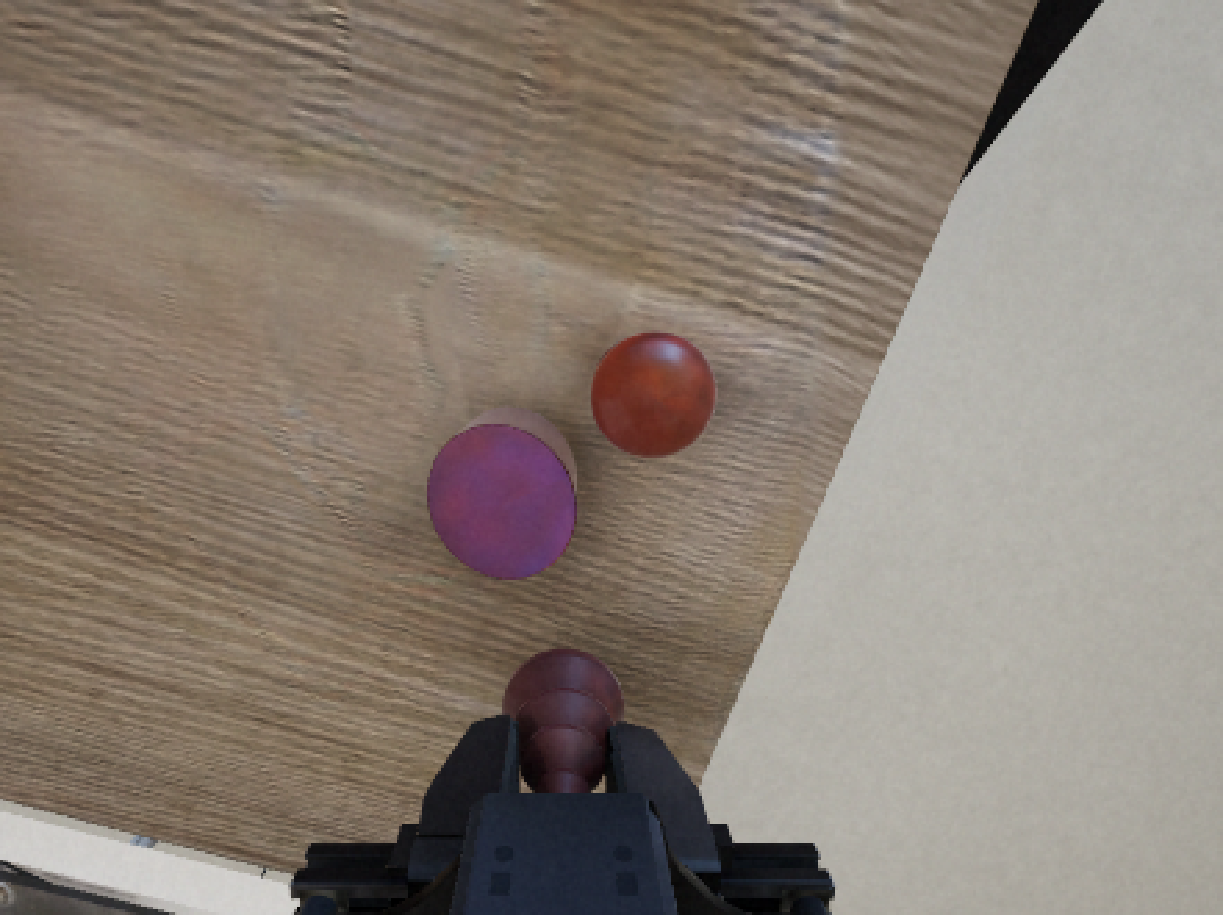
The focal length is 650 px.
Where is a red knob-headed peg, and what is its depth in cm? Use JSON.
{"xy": [655, 392], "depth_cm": 13.9}
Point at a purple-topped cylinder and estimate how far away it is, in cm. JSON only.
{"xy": [508, 533], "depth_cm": 16.7}
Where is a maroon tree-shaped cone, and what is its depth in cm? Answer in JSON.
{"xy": [572, 750], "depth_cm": 15.4}
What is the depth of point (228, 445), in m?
0.202
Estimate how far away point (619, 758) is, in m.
0.147
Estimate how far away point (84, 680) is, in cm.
22.3
